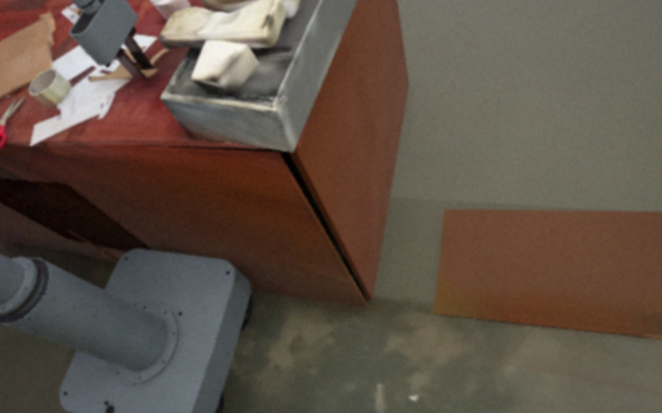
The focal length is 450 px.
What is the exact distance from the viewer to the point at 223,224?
4.117 feet

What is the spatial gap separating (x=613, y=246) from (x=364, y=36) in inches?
43.08

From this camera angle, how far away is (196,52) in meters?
0.860

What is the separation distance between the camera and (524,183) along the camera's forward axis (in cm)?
179.2

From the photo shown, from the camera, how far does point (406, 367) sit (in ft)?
5.116

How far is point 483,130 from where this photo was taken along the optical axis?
1.957 meters

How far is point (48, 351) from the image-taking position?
1.928 m

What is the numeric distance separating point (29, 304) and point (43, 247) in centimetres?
149.9

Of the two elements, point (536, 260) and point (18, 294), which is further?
point (536, 260)

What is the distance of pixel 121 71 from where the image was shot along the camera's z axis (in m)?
1.060

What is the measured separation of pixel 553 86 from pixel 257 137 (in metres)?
1.627

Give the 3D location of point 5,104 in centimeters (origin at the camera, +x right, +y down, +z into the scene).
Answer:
(-89.2, -28.1, 117.7)

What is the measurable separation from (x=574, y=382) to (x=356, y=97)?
108.5 cm

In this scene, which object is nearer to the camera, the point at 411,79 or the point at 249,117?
the point at 249,117

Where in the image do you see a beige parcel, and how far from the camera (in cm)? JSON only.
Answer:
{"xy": [194, 30], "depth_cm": 79.7}

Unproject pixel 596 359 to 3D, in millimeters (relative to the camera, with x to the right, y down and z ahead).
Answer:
(812, 468, 1445)

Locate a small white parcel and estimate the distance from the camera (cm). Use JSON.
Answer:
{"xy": [214, 69], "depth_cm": 73.3}

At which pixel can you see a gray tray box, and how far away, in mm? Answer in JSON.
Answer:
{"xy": [259, 122], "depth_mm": 799}

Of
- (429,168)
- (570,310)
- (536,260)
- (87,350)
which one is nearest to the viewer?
(87,350)

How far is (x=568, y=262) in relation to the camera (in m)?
1.595
